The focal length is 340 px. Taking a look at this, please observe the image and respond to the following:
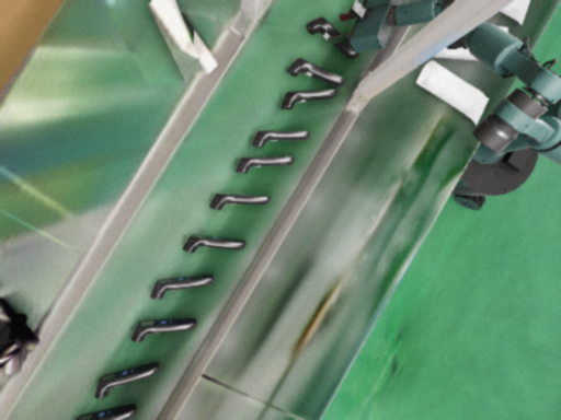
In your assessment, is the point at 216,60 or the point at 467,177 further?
the point at 467,177

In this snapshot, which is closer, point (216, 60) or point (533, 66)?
point (533, 66)

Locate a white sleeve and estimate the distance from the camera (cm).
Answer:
(460, 97), 93.9 cm

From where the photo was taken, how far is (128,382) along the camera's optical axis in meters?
0.83

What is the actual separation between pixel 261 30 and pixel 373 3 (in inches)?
11.15

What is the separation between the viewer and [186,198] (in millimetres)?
871

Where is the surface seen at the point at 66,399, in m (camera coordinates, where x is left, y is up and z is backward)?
(0.528, -0.468, -0.839)

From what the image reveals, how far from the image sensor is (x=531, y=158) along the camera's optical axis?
1.60 meters

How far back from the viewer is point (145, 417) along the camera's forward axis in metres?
0.87

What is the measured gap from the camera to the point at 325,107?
0.93m

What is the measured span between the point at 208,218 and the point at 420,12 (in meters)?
0.68

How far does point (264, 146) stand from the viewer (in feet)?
2.96

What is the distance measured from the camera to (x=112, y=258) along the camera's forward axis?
845 millimetres

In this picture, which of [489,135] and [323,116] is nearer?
[489,135]

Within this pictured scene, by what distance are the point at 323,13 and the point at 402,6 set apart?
232 mm

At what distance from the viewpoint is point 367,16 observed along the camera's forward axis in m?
0.81

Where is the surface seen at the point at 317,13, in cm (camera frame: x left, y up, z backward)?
(-9.8, 52.7, -91.3)

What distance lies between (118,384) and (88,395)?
0.10 m
